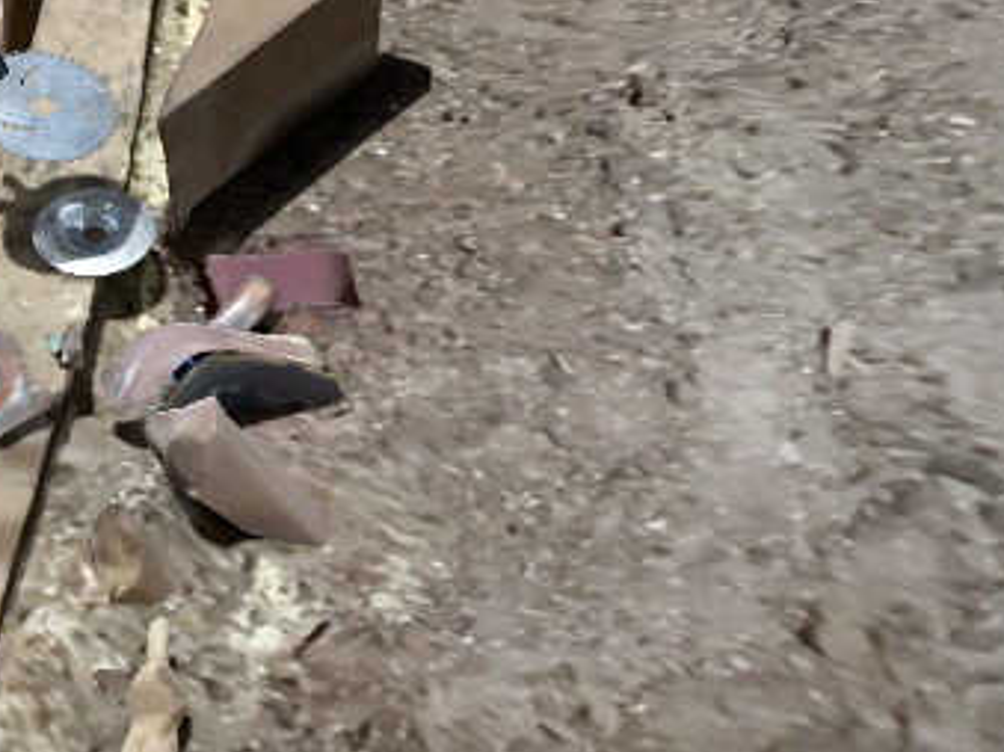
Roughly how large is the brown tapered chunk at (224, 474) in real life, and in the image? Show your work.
True size ≈ 13.0 cm
Edge pixels: (166, 412), (288, 544)
Size in the image = sqrt((288 - 166)^2 + (544 - 412)^2) = 180 px
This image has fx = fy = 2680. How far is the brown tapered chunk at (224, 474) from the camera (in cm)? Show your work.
Depth = focal length * true size / size in the image = 2680 * 13.0 / 180 = 193.6 cm
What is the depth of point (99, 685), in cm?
179.8
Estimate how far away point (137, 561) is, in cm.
184.4
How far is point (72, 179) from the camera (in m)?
2.10
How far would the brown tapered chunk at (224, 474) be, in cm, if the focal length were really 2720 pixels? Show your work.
Depth = focal length * true size / size in the image = 2720 * 13.0 / 180 = 196.4 cm
